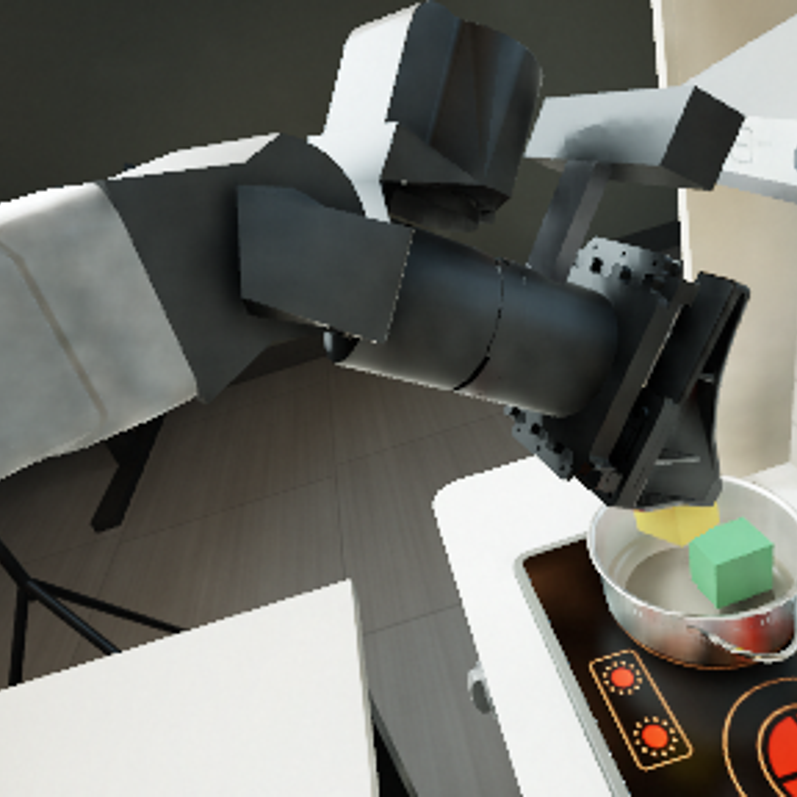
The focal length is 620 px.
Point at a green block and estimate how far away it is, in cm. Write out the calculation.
Pixel: (737, 554)
Opposite edges: (692, 576), (774, 546)
Apparent size = √((774 - 692)² + (576 - 546)²) = 87 px
Actual size ≈ 5.2 cm
Distance = focal length · actual size / apparent size = 620 · 5.2 / 87 = 37.1 cm
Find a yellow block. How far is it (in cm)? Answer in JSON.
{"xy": [654, 524], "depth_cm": 32.1}
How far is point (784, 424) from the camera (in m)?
0.459
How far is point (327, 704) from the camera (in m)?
0.548
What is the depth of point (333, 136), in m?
0.212
